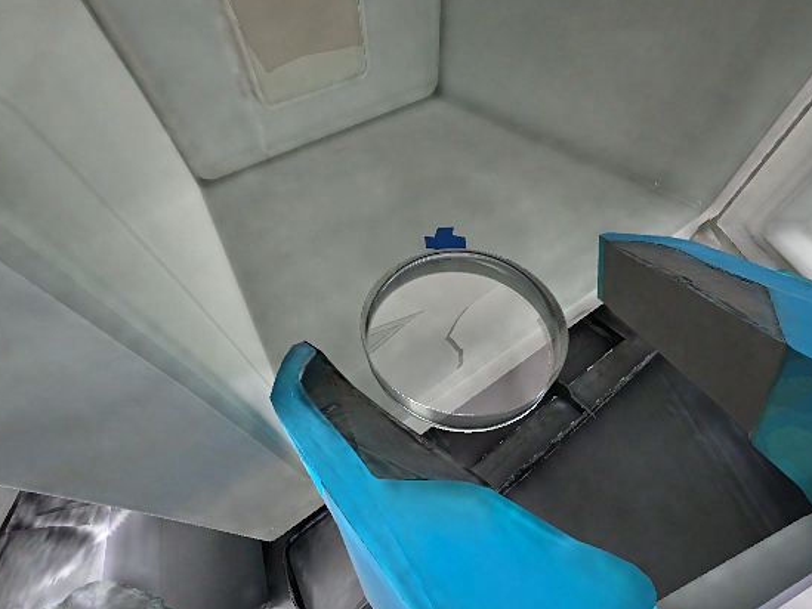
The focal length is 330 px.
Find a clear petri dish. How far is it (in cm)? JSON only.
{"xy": [456, 355], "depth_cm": 15.5}
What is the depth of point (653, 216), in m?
0.203
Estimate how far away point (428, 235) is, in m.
0.213
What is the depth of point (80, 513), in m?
0.099
